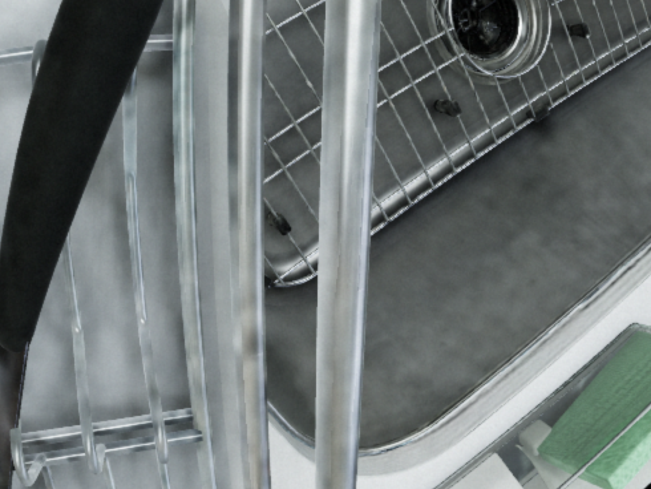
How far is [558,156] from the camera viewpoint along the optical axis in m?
0.478

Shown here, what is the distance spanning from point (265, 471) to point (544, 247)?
307 mm

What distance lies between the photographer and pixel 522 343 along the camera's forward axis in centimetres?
32.9

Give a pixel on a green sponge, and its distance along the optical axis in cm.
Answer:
[622,464], 23.4 cm

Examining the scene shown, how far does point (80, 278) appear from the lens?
0.658ft

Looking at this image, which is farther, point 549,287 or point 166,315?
point 549,287

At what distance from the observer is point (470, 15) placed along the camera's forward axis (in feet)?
1.811

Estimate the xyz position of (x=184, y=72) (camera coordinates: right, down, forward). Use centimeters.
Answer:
(-4.5, -5.6, 17.1)

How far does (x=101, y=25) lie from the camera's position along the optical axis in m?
0.113

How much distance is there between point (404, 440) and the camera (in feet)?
1.019

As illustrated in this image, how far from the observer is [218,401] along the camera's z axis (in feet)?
0.768

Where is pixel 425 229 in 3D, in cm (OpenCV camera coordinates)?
(8.7, -1.4, 48.3)

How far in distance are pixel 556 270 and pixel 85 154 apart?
1.065 feet

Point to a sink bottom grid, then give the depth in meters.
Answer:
(440,106), 0.500 meters

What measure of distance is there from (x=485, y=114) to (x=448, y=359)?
25.9 cm

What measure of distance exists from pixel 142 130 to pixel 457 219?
328mm

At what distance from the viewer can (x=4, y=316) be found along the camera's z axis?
13.6 cm

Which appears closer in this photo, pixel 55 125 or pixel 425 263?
pixel 55 125
